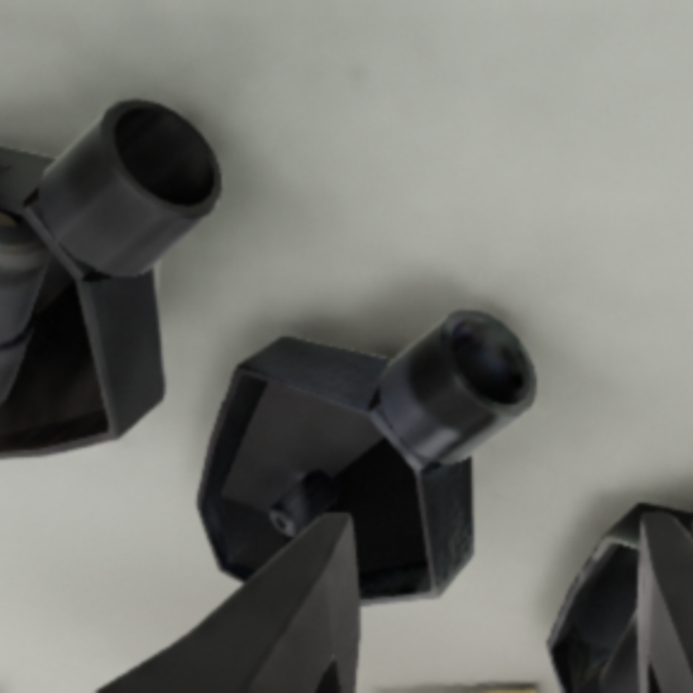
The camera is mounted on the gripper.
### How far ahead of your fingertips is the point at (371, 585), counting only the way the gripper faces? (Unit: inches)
2.9

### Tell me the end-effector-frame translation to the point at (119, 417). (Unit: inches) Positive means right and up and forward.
-2.1, -0.7, 2.0

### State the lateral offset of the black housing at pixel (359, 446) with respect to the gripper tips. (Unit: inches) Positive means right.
-1.1

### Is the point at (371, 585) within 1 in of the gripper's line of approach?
No

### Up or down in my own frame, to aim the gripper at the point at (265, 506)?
down

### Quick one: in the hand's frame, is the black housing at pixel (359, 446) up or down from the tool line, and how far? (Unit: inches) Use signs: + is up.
-2.0

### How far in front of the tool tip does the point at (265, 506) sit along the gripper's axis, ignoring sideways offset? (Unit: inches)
3.8

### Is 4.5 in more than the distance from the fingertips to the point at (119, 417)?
Yes

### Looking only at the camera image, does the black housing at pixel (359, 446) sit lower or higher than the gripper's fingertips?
Higher

